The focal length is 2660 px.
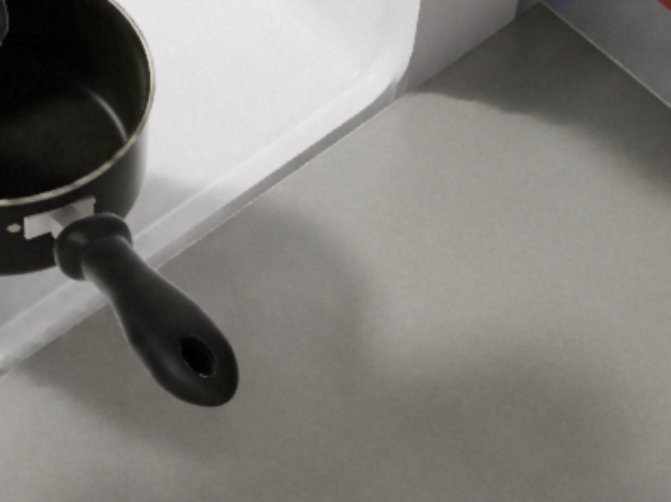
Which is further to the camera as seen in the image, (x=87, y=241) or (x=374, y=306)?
(x=374, y=306)

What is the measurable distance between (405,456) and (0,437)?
181 millimetres

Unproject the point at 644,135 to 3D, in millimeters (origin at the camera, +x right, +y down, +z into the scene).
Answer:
(155, -58, 1330)

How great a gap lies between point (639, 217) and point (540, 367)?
0.351 ft

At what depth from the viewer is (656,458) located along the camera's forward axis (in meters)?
1.211

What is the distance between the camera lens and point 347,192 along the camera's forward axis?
4.238ft

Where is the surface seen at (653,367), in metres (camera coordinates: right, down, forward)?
(0.149, 0.055, 1.242)

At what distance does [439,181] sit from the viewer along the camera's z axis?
1.300 m

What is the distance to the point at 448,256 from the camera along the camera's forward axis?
50.10 inches

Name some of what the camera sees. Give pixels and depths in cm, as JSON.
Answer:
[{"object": "small black pot", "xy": [67, 176], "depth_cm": 122.0}]

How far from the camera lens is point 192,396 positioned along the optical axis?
1.028 meters

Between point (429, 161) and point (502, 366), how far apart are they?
0.125m

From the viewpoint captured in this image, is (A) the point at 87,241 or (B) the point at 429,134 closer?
(A) the point at 87,241

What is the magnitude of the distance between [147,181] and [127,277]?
215mm

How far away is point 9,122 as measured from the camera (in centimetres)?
123.7

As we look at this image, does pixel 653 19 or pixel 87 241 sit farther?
pixel 653 19

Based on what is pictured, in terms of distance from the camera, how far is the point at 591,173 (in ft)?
4.304

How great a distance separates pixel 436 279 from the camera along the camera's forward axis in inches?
49.75
